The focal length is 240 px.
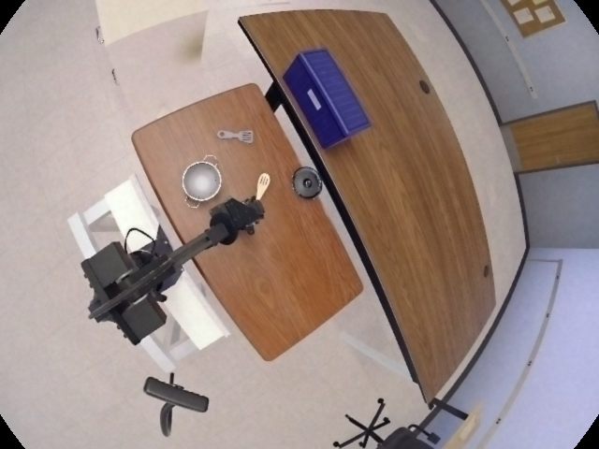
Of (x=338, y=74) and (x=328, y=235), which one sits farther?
(x=328, y=235)

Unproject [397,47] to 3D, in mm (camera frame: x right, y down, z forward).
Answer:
(412, -747, 782)

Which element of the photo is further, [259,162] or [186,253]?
[259,162]

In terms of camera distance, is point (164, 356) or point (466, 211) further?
point (466, 211)

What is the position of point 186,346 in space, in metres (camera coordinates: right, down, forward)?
(-0.331, 0.358, 0.602)

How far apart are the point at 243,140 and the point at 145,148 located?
0.27 meters

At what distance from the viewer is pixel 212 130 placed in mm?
594

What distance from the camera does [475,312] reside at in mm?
966

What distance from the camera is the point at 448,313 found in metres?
0.85

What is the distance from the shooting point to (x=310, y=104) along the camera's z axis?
0.55 metres

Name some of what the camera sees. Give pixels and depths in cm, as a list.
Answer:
- gray slotted spatula (228,135): 60.8 cm
- blue bin (307,70): 48.3 cm
- round pot lid (312,183): 70.4 cm
- silver colander (196,183): 56.7 cm

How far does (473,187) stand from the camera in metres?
0.95

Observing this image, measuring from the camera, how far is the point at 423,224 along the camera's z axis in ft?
2.53

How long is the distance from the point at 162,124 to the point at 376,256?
2.294ft

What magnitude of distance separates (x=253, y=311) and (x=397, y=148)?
66.8 cm

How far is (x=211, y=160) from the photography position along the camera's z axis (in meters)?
0.59

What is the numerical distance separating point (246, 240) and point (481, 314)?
1.26 meters

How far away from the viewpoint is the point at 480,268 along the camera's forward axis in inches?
38.26
